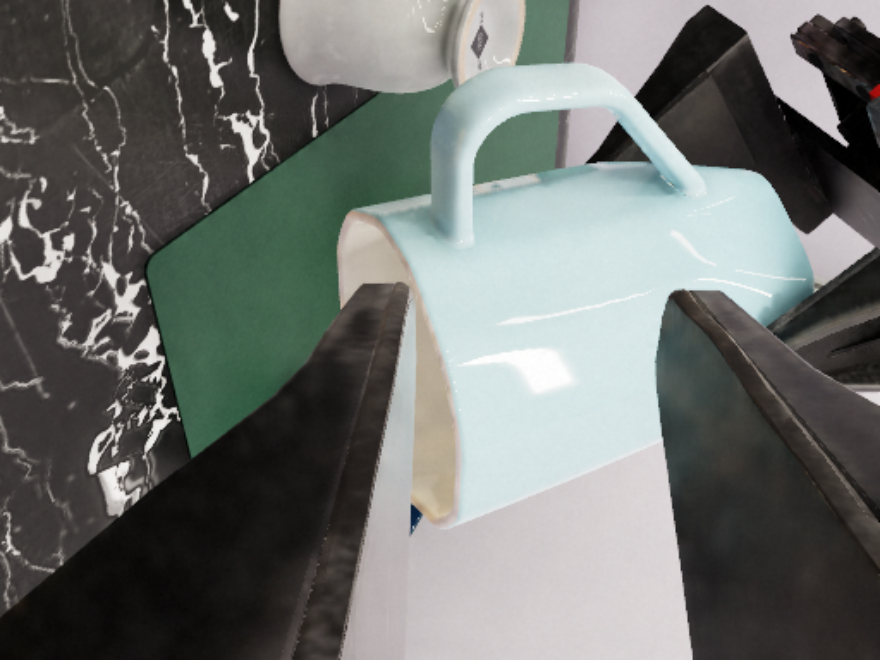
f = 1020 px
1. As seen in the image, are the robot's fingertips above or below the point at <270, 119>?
The robot's fingertips appear below the point at <270, 119> in the image.
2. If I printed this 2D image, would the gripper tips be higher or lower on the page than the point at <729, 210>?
The gripper tips are lower in the 2D image.
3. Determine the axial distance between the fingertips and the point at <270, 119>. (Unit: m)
That'd be 0.412 m.
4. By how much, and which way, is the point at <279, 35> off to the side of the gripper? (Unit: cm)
9.1 cm left, more or less.
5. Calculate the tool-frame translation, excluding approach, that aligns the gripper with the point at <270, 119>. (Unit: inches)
The gripper should go 3.8 in left and 1.6 in down.
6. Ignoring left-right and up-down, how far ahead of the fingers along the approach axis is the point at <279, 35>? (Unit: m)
0.411 m ahead.
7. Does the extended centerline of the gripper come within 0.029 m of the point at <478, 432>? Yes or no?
No.
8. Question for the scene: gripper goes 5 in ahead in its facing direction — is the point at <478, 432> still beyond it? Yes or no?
No.
